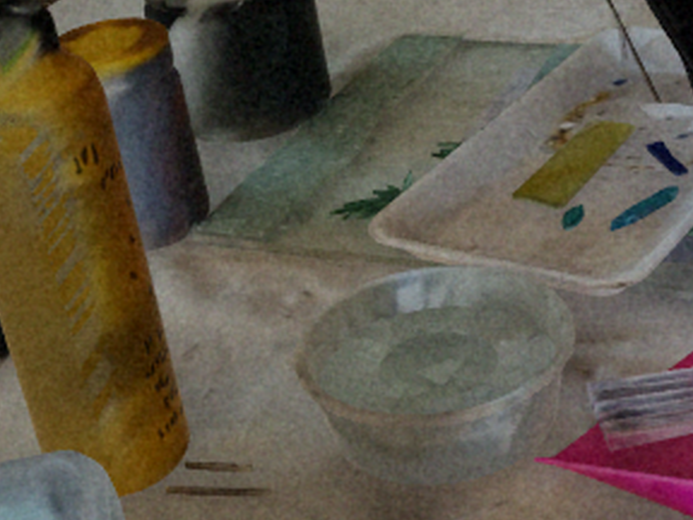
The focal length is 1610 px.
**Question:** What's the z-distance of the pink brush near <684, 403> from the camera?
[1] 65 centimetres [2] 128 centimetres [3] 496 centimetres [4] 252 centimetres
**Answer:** [1] 65 centimetres

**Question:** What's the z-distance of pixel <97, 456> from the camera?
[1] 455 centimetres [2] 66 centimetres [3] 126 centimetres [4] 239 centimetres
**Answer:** [2] 66 centimetres

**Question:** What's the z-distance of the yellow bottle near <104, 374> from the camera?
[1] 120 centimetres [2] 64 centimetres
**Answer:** [2] 64 centimetres

